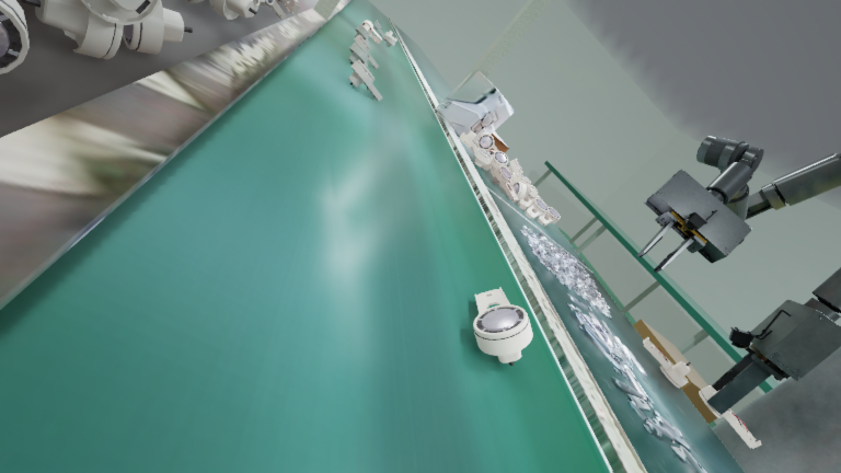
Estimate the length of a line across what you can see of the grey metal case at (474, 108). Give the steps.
Real span ≈ 15.7 cm
Opposite edges: (453, 129), (496, 88)
Apparent span = √((496 − 453)² + (129 − 88)²) = 59 px
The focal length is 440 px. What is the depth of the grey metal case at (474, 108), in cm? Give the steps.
Depth = focal length × real span / apparent span = 440 × 15.7 / 59 = 117.1 cm
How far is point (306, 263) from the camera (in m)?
0.276
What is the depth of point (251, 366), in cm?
19.0
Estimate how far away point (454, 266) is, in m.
0.455
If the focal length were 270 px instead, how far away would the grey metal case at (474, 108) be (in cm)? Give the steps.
Depth = focal length × real span / apparent span = 270 × 15.7 / 59 = 71.8 cm
